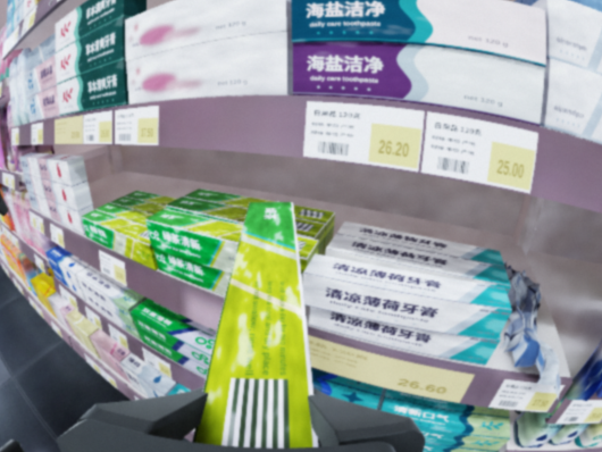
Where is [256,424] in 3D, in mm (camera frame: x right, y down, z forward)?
(-13, 63, 81)

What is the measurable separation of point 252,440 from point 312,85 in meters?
0.225

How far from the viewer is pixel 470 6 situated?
14.3 cm

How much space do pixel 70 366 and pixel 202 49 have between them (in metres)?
1.270

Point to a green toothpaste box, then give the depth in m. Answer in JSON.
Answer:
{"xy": [278, 387], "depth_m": 0.095}

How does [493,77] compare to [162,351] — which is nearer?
[493,77]

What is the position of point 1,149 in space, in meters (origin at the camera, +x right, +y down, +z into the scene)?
(-0.976, -0.244, 0.606)

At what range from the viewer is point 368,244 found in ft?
1.087

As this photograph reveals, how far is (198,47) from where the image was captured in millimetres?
238

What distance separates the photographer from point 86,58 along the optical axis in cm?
29.5

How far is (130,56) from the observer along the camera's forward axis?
27.0 centimetres

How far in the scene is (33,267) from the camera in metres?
0.881

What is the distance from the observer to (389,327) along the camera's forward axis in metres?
0.286

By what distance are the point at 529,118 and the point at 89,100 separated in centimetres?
50.2

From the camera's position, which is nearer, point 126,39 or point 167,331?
point 126,39

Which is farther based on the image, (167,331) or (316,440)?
(167,331)

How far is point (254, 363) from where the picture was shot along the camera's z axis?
0.343 ft

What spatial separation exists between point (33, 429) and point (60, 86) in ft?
3.625
